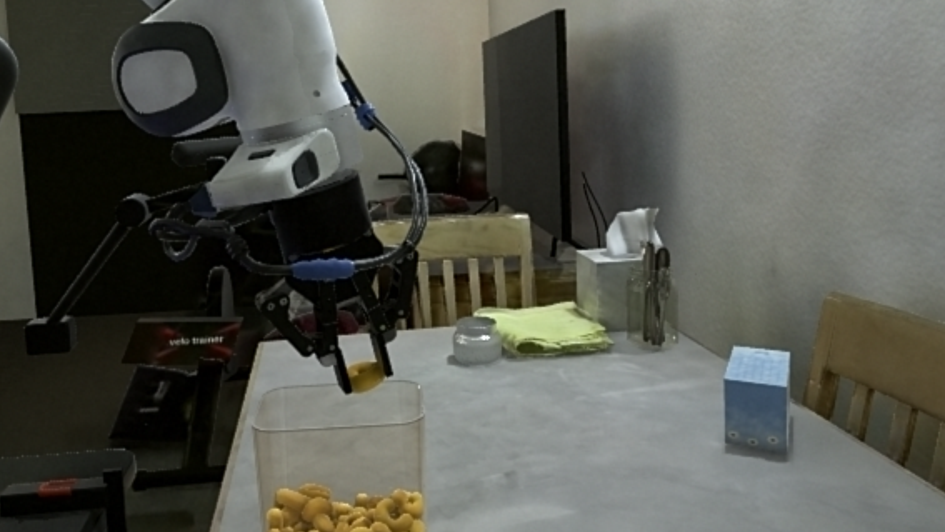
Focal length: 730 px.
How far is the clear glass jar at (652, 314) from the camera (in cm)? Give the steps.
True size ≈ 13.1 cm
Endpoints: (652, 270), (652, 349)
Size in pixels = 349 - 270 = 79 px
Depth = focal length · true size / size in pixels = 730 · 13.1 / 79 = 121.1 cm
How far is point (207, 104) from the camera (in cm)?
53.6
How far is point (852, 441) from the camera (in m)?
0.88
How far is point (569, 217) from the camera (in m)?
2.01
